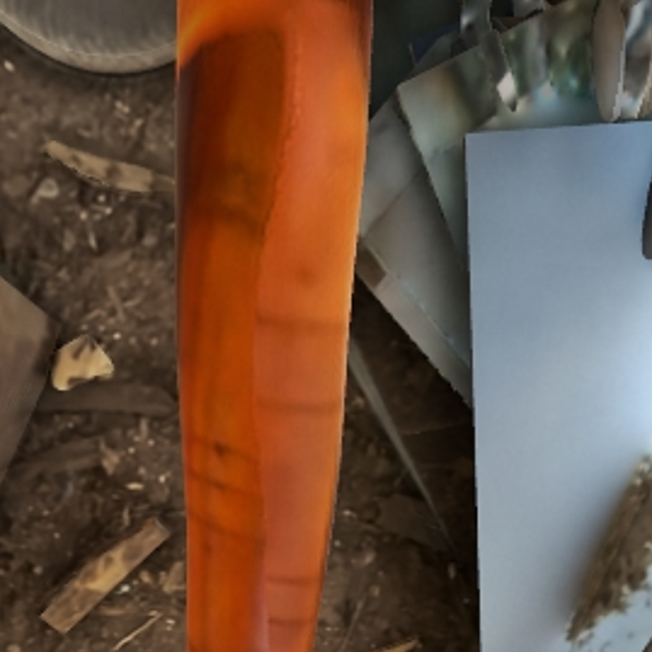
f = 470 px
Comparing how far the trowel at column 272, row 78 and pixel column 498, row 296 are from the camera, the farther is pixel column 498, row 296.
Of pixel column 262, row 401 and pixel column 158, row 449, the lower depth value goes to pixel column 262, row 401.
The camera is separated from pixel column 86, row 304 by 16 cm.
